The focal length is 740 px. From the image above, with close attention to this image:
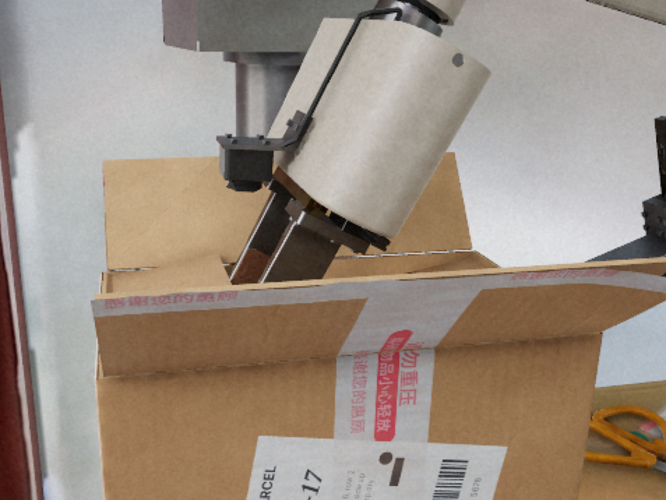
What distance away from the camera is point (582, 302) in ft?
1.07

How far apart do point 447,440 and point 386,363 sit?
0.06 meters

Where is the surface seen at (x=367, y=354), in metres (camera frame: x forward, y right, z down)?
(0.342, 0.016, 0.048)

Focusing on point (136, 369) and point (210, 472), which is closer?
point (136, 369)

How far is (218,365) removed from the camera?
32.0cm

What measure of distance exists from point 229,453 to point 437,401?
102mm

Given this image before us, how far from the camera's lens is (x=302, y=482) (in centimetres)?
35.1

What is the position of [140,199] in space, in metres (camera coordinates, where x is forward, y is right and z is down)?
(0.454, -0.119, -0.031)

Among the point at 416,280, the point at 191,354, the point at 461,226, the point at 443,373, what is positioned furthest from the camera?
the point at 461,226

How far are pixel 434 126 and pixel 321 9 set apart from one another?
0.50 metres

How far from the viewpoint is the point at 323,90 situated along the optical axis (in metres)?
0.35

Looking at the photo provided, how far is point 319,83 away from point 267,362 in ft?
0.47

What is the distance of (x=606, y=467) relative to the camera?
0.58 meters

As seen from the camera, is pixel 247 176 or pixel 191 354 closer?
pixel 191 354

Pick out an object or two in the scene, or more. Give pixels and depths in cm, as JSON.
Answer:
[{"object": "yellow handled scissors", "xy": [631, 443], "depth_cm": 60.5}]

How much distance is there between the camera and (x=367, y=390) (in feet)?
1.14

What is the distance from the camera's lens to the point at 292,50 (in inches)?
30.20

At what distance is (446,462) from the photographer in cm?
37.1
